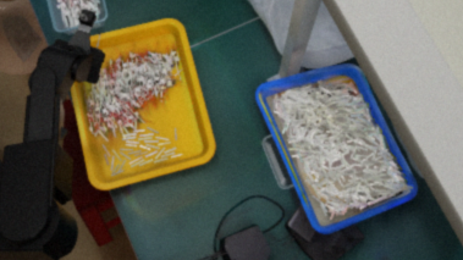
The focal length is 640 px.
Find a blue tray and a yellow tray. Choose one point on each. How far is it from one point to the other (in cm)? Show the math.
Blue tray: at (269, 88), depth ≈ 134.2 cm
Yellow tray: at (182, 98), depth ≈ 138.0 cm
Offset in the image plane ≈ 18.7 cm
Depth offset = 138.0 - 134.2 = 3.8 cm
Total distance = sqrt(offset in the image plane^2 + depth offset^2) = sqrt(18.7^2 + 3.8^2) = 19.1 cm
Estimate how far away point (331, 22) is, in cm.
132.3
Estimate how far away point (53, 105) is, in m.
1.106
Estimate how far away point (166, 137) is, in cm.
135.0
